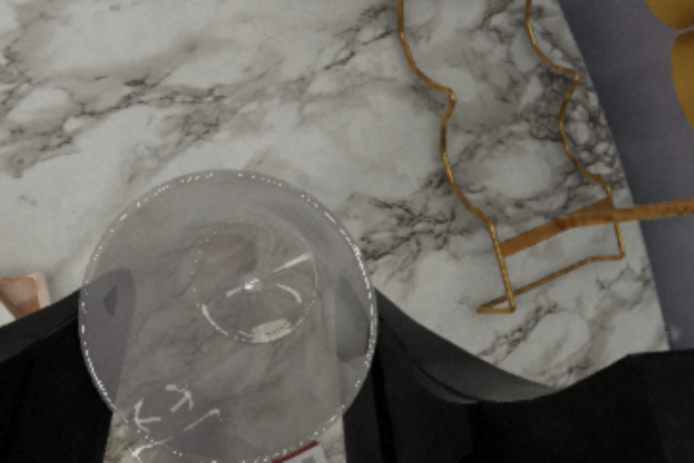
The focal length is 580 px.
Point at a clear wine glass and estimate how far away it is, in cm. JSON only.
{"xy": [194, 333], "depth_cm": 18.0}
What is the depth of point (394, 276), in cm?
44.1
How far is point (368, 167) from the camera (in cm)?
43.9
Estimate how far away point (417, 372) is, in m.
0.09
